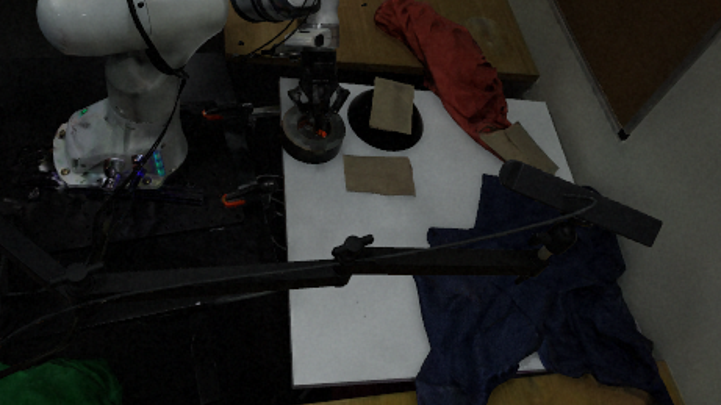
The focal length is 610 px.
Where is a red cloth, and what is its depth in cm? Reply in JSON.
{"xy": [485, 97], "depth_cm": 167.1}
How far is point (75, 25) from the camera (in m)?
0.794
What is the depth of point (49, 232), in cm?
103.0
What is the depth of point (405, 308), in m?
1.246
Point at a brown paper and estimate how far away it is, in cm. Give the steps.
Position in the image: (388, 177)
Edges: (344, 174), (412, 176)
Apparent span = sqrt((412 - 344)^2 + (176 - 174)^2) = 68 px
Real span: about 16.6 cm
Depth = focal length * real span / apparent span = 610 * 16.6 / 68 = 148.9 cm
